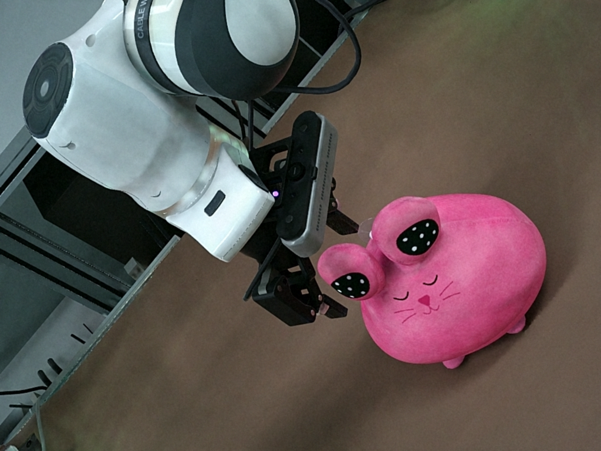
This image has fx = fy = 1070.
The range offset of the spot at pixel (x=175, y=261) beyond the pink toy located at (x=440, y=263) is 49 cm.
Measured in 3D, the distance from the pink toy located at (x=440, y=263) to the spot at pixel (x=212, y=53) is 35 cm.
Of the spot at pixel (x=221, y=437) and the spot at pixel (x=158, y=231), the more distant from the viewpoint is the spot at pixel (x=158, y=231).
